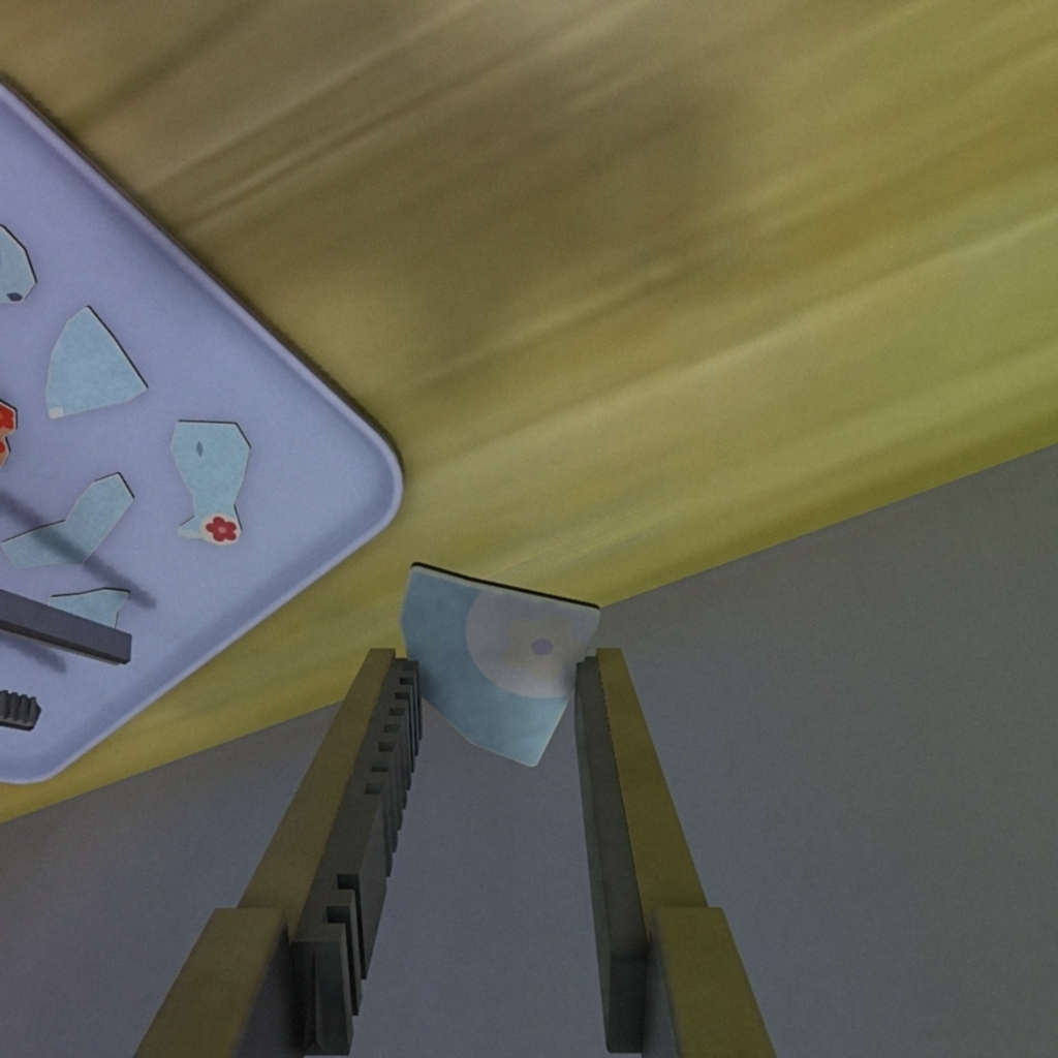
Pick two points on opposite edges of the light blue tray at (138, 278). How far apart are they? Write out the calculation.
Real size ≈ 14.1 cm
Edge pixels: (15, 430), (379, 430)
Size in the image = 379 − 15 = 364 px
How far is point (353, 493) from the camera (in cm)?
33.8
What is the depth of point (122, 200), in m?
0.262
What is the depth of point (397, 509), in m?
0.331
